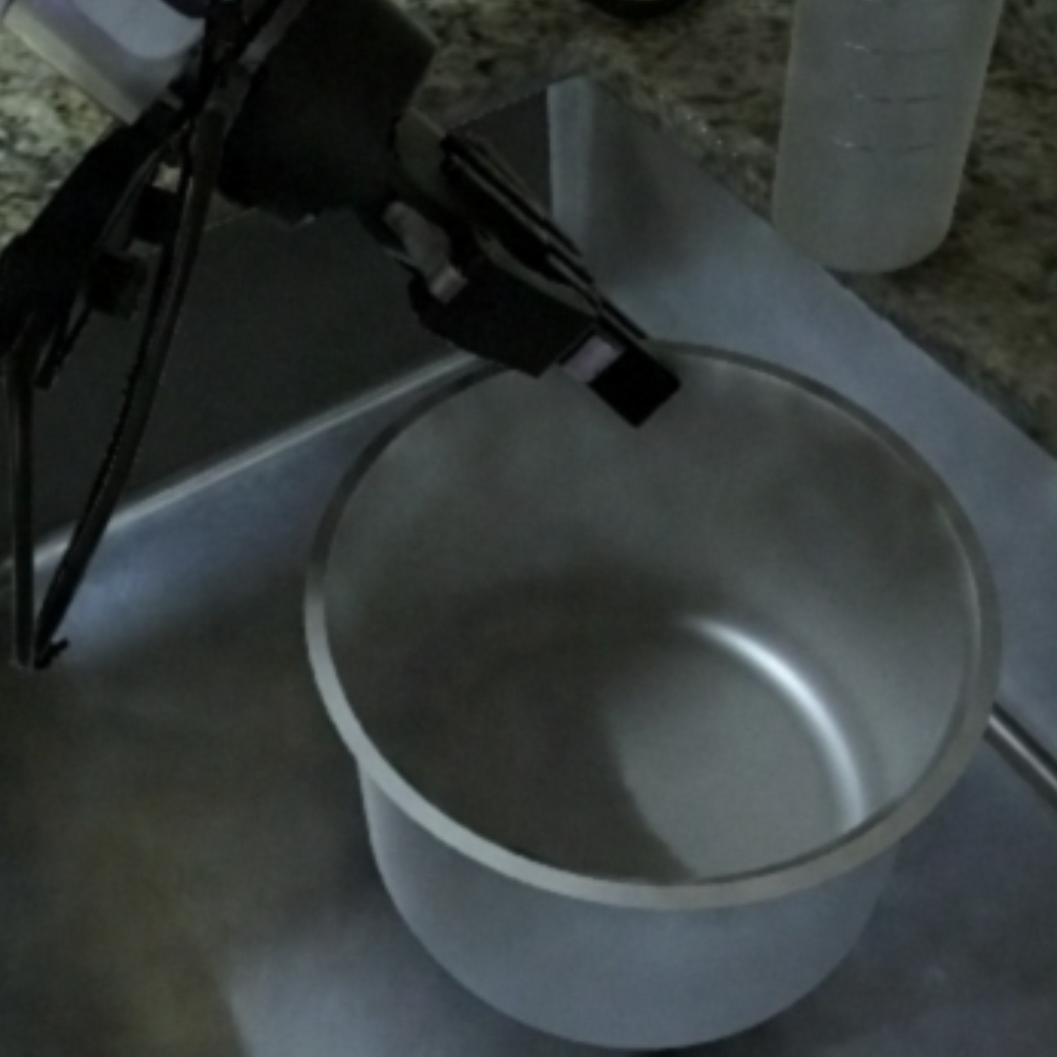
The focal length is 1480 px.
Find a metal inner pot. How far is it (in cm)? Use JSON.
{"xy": [526, 643], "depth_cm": 57.2}
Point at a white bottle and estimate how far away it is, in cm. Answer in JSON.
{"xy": [930, 29], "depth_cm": 44.0}
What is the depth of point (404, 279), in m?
0.678
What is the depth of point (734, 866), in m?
0.508
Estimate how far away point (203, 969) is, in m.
0.535
